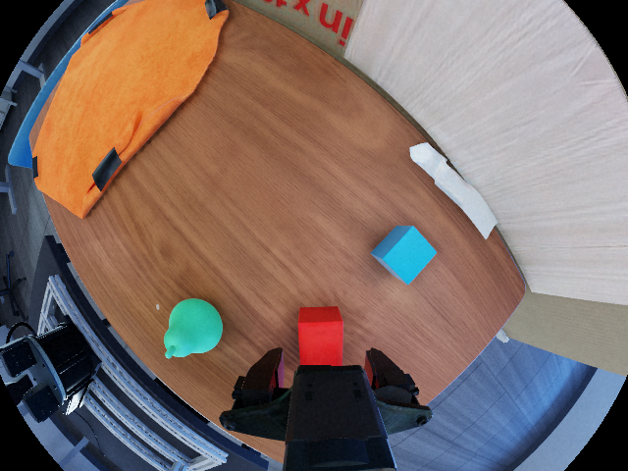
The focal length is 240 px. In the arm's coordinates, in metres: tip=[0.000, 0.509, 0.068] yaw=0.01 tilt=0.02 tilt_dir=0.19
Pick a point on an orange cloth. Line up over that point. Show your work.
Orange cloth: at (97, 81)
Spot straight below the gripper: (322, 353)
Offset right in the picture: about -0.262 m
Offset up in the picture: about 0.267 m
Picture right, in the arm's axes = (cos(yaw), sin(yaw)) = (cos(0.01), sin(0.01)) = (1.000, 0.010)
Picture up, in the arm's axes = (-sin(yaw), cos(yaw)) = (-0.010, 1.000)
Move = offset right * picture right + offset up * picture up = -0.262 * (1.000, 0.010) + 0.267 * (-0.010, 1.000) = (-0.265, 0.264) m
New position = tip + move = (0.000, 0.509) + (-0.265, 0.264) = (-0.265, 0.773) m
Length of the move = sqrt((-0.265)^2 + 0.264^2) = 0.374 m
Lined up before moving (within 0.02 m)? 0.374 >= 0.02, so no
